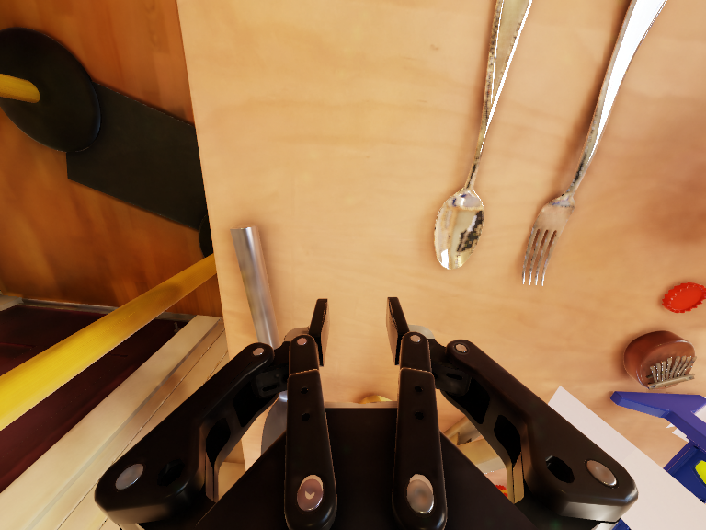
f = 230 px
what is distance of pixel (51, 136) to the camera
0.826 metres
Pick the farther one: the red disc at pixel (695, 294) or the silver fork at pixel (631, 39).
the red disc
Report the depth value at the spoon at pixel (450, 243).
0.207 metres
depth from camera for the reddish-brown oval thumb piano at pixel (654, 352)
0.233 metres
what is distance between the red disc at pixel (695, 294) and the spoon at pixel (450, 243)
0.243 metres
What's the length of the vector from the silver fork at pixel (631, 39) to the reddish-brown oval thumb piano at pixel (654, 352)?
0.277 metres
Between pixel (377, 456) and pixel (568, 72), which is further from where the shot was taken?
pixel (568, 72)
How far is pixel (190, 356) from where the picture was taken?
0.950 metres
